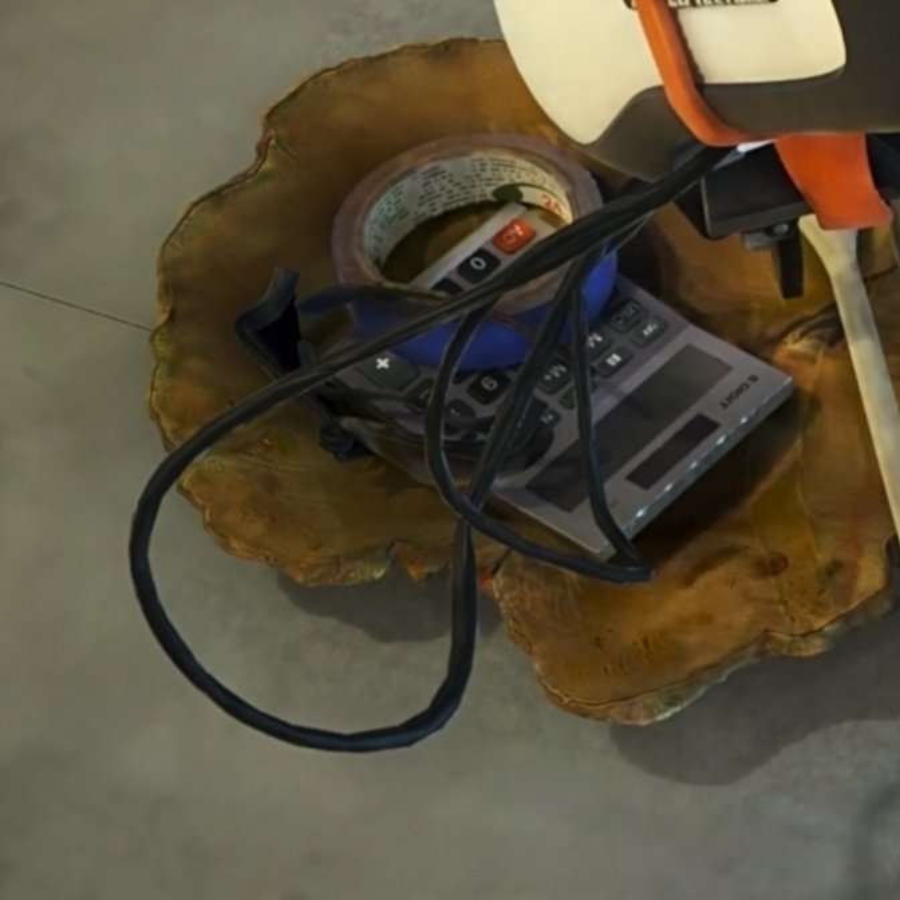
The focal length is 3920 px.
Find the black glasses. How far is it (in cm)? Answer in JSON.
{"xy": [273, 331], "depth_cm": 136.9}
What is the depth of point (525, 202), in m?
1.424
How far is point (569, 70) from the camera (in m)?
0.986
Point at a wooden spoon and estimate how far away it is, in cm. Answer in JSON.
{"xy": [868, 379], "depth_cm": 131.9}
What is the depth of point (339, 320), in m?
1.398
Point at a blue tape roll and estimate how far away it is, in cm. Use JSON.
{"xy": [394, 189], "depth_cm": 139.7}
